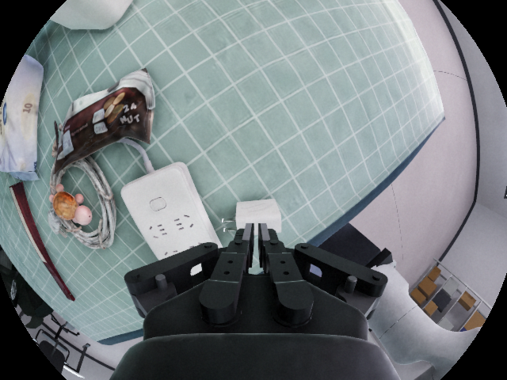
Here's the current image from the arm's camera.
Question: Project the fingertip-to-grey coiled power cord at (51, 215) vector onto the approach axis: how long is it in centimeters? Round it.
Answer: About 2 cm.

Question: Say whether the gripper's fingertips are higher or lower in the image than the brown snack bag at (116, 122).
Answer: Lower.

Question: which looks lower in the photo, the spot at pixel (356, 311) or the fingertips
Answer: The spot at pixel (356, 311).

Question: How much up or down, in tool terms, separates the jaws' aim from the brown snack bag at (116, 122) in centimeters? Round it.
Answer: 11 cm up.

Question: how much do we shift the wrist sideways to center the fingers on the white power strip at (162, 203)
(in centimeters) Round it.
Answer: 11 cm left.

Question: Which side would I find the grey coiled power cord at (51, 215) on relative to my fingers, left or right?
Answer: Left.

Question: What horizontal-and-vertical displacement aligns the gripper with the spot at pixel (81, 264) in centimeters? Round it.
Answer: 35 cm left; 13 cm down.

